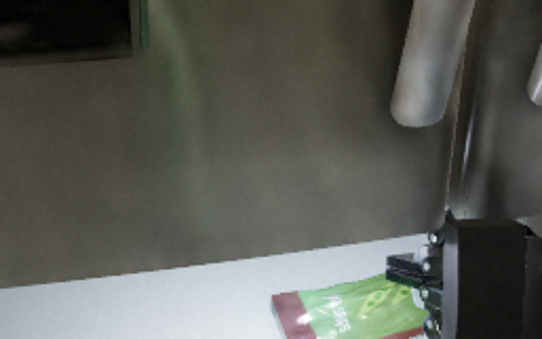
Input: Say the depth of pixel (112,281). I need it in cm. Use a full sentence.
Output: The image puts pixel (112,281) at a depth of 92.7cm.
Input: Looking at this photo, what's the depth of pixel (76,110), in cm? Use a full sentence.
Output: Seen from the camera, pixel (76,110) lies at a depth of 63.2cm.
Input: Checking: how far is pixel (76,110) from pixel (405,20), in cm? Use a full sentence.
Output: The estimated distance from pixel (405,20) to pixel (76,110) is 15.3cm.
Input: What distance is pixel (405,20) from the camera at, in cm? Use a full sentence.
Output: From the look of it, pixel (405,20) is 63.5cm from the camera.
